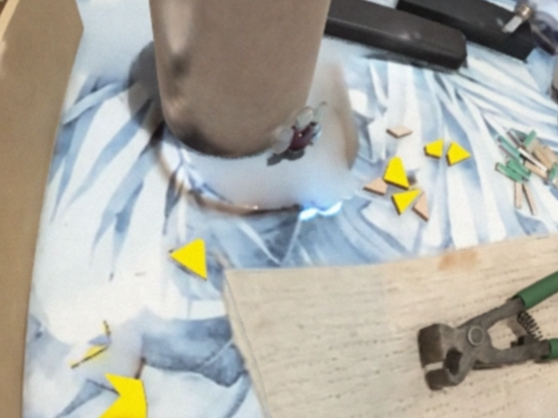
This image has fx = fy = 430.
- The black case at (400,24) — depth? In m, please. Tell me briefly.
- The camera sees the black case at (400,24) at a depth of 0.283 metres.
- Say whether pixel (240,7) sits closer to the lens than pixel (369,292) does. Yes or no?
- Yes.
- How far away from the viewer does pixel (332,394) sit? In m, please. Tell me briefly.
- Seen from the camera, pixel (332,394) lies at a depth of 0.194 metres.
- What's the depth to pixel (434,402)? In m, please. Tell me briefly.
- From the viewpoint of this photo, pixel (434,402) is 0.197 metres away.
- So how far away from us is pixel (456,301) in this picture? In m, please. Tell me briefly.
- The z-distance from the camera to pixel (456,301) is 0.221 metres.
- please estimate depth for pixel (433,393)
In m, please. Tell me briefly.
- Looking through the camera, pixel (433,393) is about 0.199 metres away.
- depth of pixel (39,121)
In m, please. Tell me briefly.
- The distance from the camera to pixel (39,121) is 0.204 metres.
